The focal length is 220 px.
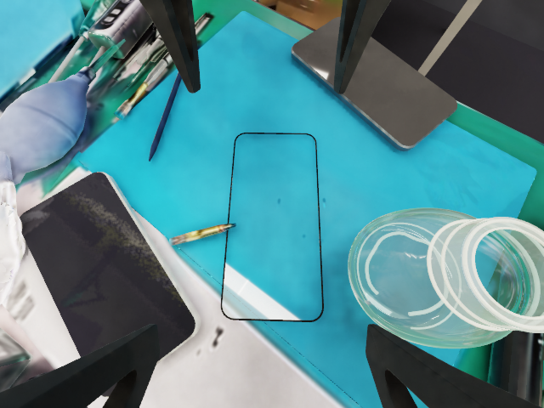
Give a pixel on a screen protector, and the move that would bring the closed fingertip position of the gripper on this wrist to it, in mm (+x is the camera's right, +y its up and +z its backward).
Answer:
[273, 200], offset (5, 56, -88)

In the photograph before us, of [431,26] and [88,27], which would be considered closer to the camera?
[88,27]

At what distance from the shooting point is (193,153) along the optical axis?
0.19m

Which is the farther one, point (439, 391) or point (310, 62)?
point (310, 62)

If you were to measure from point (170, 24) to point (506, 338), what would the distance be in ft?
0.83

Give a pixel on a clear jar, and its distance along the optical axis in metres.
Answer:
(456, 275), 0.084 metres

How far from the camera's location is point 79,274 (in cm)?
15.5

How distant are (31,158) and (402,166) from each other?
0.953ft

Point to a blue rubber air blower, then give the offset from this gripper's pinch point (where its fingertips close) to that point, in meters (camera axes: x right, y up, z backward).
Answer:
(40, 111), offset (-0.168, 0.122, -0.076)

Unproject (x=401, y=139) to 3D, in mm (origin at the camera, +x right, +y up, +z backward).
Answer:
(108, 53, -184)

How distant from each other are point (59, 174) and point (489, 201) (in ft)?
1.17

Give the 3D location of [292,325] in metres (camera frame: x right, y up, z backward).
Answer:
(0.014, -0.082, -0.151)

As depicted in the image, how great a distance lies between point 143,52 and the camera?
22.8cm

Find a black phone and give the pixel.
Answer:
(106, 273)

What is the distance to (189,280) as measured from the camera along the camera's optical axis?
162 mm

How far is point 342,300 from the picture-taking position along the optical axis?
15.6 centimetres

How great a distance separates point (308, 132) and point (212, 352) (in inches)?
7.25

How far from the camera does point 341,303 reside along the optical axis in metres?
0.15

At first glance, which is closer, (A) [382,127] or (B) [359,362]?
(B) [359,362]

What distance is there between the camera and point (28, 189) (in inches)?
7.38

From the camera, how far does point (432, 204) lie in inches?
6.92
